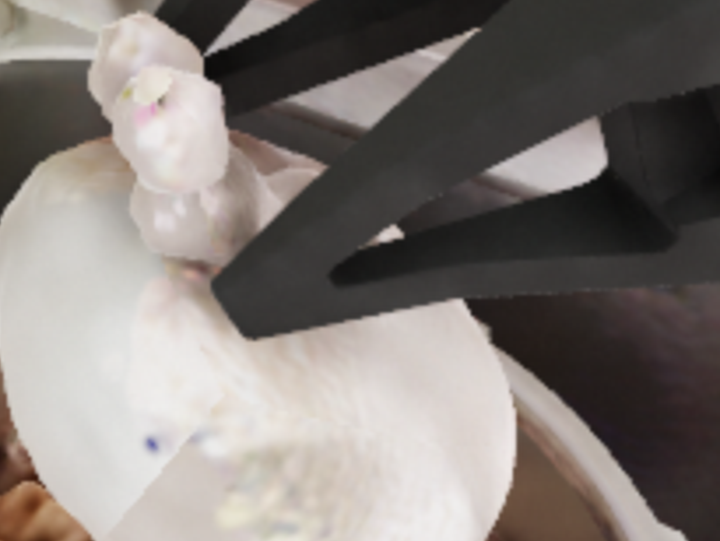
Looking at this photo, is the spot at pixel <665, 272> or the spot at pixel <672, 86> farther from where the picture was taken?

the spot at pixel <665, 272>

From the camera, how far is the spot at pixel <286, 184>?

22.5 cm

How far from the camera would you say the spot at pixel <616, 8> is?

16.6 cm

